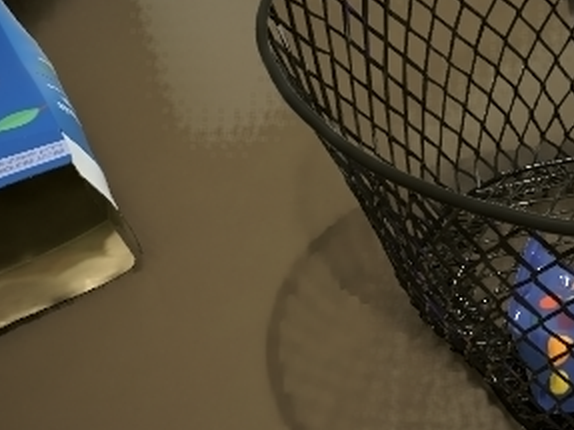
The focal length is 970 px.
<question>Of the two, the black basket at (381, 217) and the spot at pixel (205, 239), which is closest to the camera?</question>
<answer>The black basket at (381, 217) and the spot at pixel (205, 239) differ in depth, and the closer of them is the black basket at (381, 217).</answer>
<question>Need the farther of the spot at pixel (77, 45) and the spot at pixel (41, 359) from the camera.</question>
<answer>Ranking the spot at pixel (77, 45) and the spot at pixel (41, 359) by depth, the farther comes out as the spot at pixel (77, 45).</answer>
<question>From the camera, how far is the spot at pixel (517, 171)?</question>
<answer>The camera is separated from the spot at pixel (517, 171) by 14.3 inches.</answer>
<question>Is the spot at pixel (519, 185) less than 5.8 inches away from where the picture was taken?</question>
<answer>no</answer>
